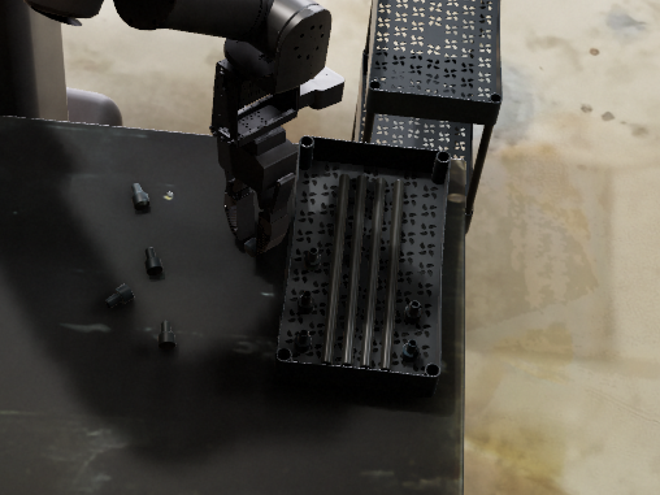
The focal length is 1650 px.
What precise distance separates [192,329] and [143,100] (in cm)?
120.3

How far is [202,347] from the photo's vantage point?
1915 mm

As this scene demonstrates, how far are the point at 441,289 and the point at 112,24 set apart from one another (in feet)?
4.695

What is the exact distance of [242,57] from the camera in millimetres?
1775

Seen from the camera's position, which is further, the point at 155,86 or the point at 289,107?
the point at 155,86

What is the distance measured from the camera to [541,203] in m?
2.996

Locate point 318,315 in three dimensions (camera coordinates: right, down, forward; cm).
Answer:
(-1.3, 8.0, 194.8)

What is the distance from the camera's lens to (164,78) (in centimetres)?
309.1

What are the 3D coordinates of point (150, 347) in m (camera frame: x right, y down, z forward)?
(-0.208, 0.116, 1.910)

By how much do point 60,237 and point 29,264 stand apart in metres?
0.052

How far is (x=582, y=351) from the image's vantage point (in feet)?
9.260

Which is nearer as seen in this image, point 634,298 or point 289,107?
point 289,107

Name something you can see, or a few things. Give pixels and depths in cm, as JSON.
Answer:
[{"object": "black open tray", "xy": [311, 148], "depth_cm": 202.2}, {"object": "metallic grey pole", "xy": [387, 316], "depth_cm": 193.8}]

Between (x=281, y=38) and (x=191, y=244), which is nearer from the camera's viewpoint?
(x=281, y=38)

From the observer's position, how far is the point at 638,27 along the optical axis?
326.4 centimetres

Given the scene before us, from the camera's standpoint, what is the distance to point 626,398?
277.7 centimetres

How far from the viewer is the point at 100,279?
195.3cm

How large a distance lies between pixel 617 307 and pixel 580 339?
0.101m
